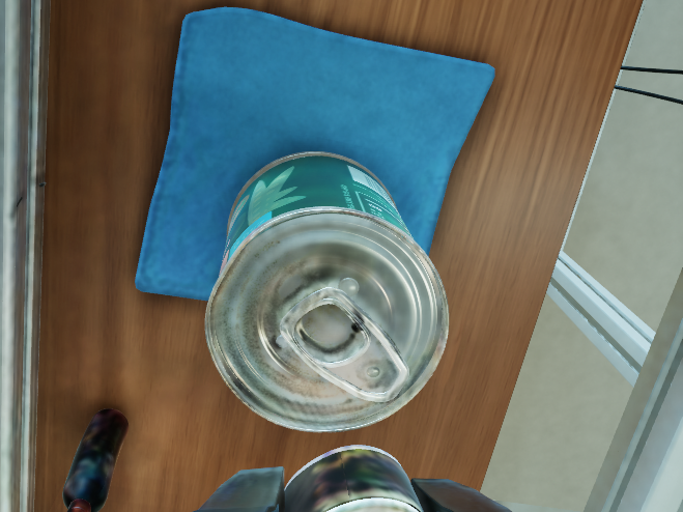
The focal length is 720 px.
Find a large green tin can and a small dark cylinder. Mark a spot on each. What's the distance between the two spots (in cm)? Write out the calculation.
Large green tin can: pixel (347, 280), depth ≈ 19.9 cm
Small dark cylinder: pixel (105, 433), depth ≈ 29.4 cm
Gap across the image ≈ 10.7 cm
Depth gap = 29.4 − 19.9 = 9.5 cm
Distance = √(gap across the image² + depth gap²) = √(10.7² + 9.5²) = 14.3 cm
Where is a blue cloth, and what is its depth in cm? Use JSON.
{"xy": [343, 95], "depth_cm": 25.6}
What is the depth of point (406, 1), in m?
0.25
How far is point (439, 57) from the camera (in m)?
0.25
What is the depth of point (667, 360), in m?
0.29
